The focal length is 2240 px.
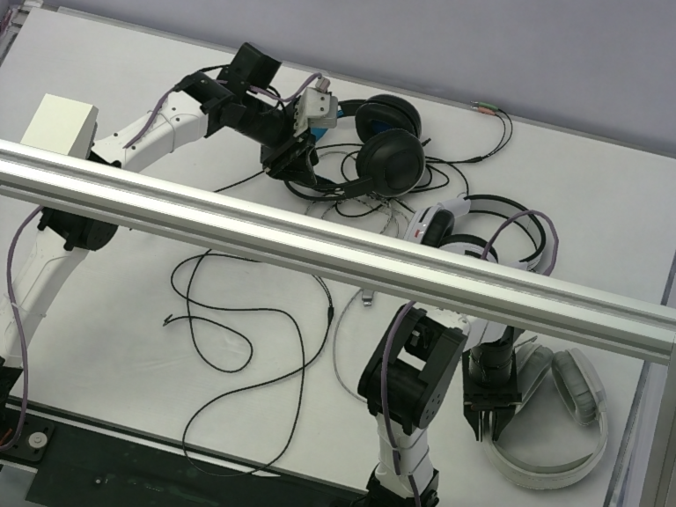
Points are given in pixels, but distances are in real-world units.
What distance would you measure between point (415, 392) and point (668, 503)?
514 mm

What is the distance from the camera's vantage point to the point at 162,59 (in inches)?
141.03

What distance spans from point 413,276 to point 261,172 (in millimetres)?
1359

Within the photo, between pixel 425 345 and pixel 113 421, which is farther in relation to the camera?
pixel 113 421

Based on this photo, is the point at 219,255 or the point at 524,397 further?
the point at 219,255

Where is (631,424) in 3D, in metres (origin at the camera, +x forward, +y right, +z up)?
(3.190, 0.417, -0.243)

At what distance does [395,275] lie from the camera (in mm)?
2108

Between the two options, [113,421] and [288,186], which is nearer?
[113,421]

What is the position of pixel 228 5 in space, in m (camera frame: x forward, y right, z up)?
(3.524, -0.172, 0.389)

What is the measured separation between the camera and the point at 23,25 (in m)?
3.629

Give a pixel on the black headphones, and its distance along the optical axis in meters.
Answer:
(385, 172), 3.349 meters

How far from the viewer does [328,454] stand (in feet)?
10.313

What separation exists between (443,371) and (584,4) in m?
0.783

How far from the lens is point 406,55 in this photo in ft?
11.427

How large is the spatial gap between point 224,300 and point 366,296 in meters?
0.210

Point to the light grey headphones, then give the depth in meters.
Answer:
(584, 408), 3.106 meters

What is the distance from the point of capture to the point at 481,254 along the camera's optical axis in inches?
122.70

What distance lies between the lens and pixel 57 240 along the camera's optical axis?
3030 mm

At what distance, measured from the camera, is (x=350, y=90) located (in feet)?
11.612
